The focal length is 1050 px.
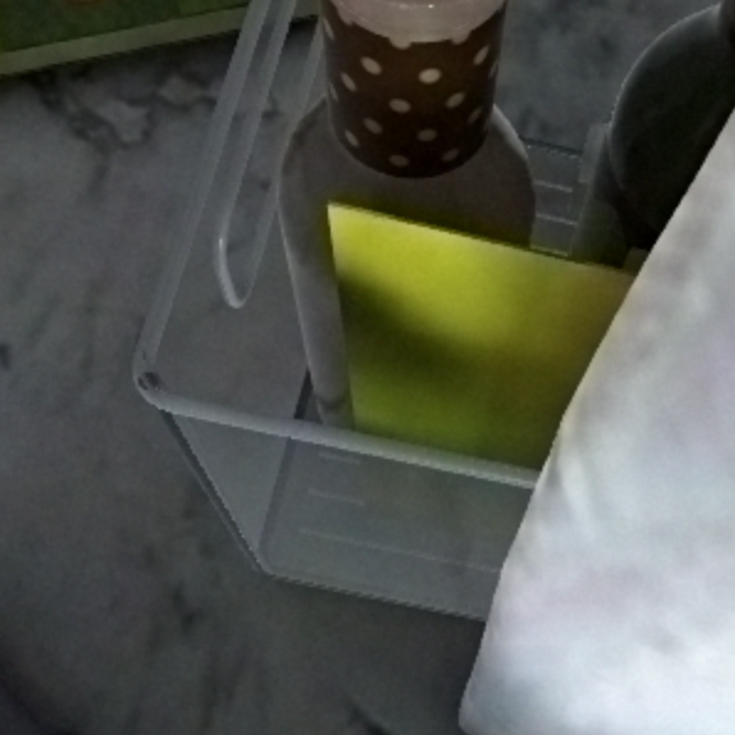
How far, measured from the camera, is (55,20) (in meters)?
0.321

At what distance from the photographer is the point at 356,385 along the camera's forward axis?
19.5cm

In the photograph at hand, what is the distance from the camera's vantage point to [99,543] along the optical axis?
0.277 m

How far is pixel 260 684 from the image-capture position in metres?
0.262

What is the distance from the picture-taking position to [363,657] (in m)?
0.264

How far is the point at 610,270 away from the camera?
134mm

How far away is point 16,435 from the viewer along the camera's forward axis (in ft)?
0.950

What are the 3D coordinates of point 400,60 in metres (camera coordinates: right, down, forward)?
(0.005, -0.039, 0.144)

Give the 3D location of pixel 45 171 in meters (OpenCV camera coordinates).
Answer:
(-0.087, -0.053, 0.321)

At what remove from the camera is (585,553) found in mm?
121

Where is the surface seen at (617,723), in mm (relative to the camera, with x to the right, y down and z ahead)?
(43, 61, 172)

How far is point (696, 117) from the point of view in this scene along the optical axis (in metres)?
0.185
